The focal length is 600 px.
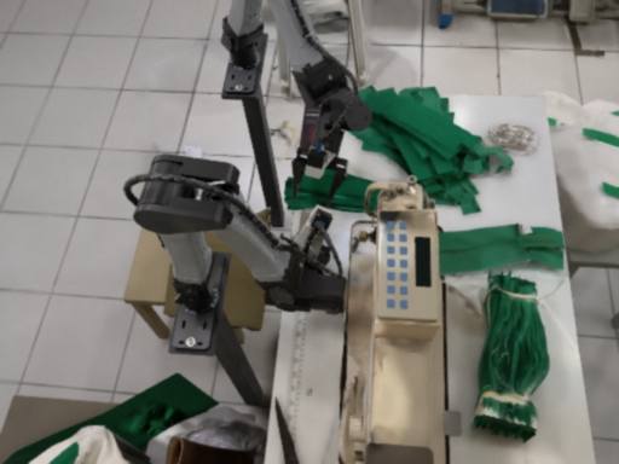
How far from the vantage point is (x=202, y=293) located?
40.30 inches

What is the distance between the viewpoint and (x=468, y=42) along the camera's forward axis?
2.484 m

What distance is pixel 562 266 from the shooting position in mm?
1142

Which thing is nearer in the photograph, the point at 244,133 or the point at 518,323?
the point at 518,323

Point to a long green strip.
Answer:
[476,256]

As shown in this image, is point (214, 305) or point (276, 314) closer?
point (214, 305)

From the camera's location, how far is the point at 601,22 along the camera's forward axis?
249.7cm

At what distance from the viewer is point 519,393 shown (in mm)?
984

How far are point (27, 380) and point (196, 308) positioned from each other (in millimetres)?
1082

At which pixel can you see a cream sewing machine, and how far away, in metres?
(394,360), 0.862 metres

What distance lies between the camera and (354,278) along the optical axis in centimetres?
117.1

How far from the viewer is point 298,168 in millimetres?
1169

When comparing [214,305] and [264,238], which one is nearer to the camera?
[264,238]

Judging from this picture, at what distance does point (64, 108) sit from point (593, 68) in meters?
2.128

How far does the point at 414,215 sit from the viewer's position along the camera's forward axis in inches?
35.36

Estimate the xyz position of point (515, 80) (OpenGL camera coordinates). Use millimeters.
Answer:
(816, 601, -2370)

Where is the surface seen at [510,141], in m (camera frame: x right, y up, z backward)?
(0.435, 0.195, -1.293)

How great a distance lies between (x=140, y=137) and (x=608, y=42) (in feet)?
6.307

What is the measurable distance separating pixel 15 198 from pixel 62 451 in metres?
1.347
